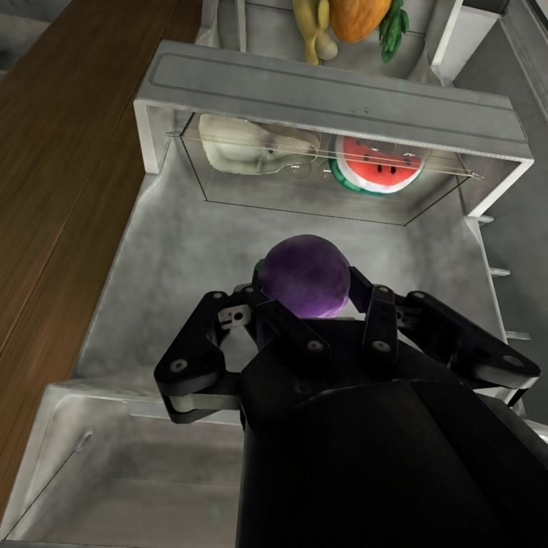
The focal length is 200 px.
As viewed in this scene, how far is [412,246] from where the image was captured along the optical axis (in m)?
0.352

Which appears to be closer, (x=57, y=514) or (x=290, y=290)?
(x=290, y=290)

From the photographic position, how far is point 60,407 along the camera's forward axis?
156 mm

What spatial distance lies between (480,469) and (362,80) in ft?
0.984

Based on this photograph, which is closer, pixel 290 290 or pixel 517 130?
pixel 290 290

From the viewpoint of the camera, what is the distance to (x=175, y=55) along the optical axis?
0.646 ft

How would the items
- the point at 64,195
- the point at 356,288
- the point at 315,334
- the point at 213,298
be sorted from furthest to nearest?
1. the point at 64,195
2. the point at 356,288
3. the point at 213,298
4. the point at 315,334

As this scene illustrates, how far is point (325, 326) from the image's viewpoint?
9.5cm

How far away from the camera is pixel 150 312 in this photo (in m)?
0.275

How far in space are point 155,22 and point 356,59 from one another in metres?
0.807

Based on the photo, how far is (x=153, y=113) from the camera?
20.0 centimetres

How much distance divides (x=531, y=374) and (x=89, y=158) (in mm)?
791

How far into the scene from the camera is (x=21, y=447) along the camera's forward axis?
1.067ft

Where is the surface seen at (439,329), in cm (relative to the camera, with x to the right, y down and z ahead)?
(8.4, 2.8, 10.1)

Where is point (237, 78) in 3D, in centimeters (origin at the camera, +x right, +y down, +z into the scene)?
(-3.6, -19.2, 19.4)

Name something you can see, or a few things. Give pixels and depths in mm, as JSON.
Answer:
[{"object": "orange pineapple toy", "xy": [342, 21], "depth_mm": 339}]

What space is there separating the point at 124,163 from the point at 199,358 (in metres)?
0.658

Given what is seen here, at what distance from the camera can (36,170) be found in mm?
484
